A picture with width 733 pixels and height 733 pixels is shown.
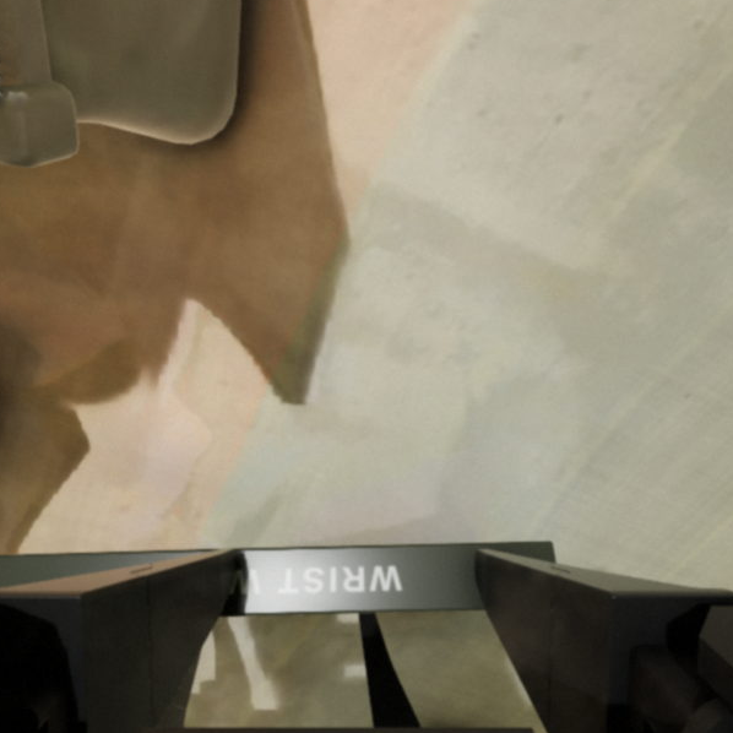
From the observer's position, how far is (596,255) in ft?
0.571

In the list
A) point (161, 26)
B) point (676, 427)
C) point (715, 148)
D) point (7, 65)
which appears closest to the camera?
point (7, 65)

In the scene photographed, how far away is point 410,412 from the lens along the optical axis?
21.1cm

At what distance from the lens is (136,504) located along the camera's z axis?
0.772 ft

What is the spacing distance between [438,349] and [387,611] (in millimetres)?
101

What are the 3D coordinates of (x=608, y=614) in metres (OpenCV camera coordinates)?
(0.044, 0.045, 0.084)

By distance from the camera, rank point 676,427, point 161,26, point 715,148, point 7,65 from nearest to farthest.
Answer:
point 7,65
point 161,26
point 715,148
point 676,427

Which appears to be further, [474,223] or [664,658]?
[474,223]

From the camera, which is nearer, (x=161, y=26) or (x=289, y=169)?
(x=161, y=26)

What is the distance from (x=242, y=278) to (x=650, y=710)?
167 mm

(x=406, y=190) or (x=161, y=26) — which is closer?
(x=161, y=26)

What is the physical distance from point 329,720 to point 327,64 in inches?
14.89

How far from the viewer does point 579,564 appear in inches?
10.00

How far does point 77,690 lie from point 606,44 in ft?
0.680

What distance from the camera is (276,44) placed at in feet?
0.461

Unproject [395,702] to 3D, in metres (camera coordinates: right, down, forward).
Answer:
(0.012, 0.140, 0.193)

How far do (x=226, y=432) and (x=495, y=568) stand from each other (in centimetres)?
13.4

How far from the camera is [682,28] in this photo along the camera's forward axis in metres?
0.137

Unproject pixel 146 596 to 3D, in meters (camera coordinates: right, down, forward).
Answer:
(-0.049, 0.051, 0.101)

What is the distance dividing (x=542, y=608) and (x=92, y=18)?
15.2cm

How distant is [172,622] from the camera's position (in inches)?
4.41

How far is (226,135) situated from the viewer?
0.153 metres

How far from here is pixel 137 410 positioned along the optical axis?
21.5 centimetres
